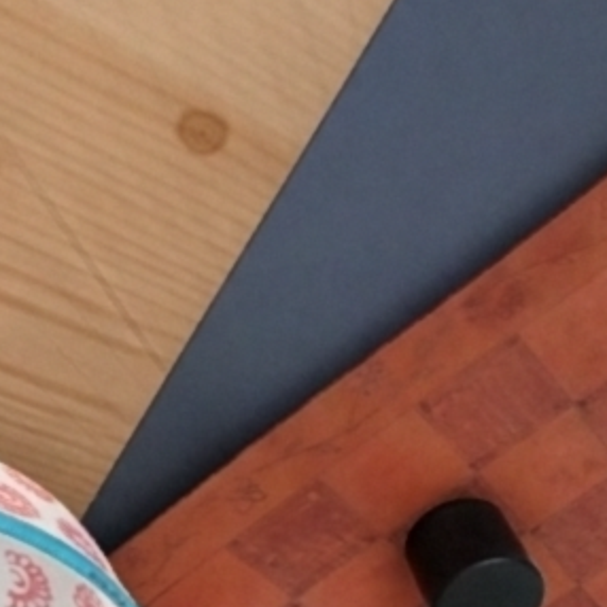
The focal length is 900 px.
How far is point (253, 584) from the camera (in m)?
0.235
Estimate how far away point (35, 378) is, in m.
0.201
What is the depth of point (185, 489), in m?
0.220
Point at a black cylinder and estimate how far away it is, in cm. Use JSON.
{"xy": [463, 565], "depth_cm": 21.3}
